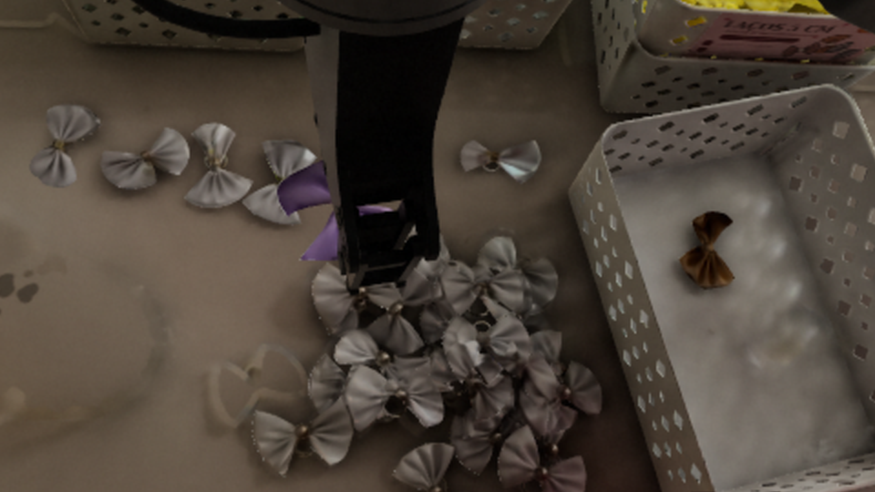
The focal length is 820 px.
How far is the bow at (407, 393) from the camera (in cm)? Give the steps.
Actual size ~ 4.5 cm
Edges: (346, 397), (441, 392)
Apparent size = sqrt((441 - 346)**2 + (397 - 392)**2) = 95 px
Depth = focal length * actual size / apparent size = 820 * 4.5 / 95 = 38.8 cm
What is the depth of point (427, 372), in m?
0.40
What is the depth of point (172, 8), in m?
0.17
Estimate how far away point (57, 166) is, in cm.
42.2
